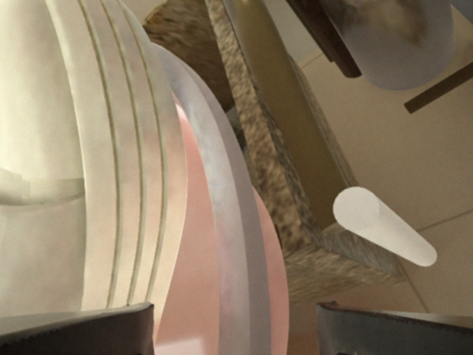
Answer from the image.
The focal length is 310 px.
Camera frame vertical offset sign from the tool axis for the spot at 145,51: up
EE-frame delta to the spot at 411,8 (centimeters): right: 17.5, up: 19.1, forward: 20.3
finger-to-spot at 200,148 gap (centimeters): 5.1
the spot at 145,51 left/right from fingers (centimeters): left: 2.9
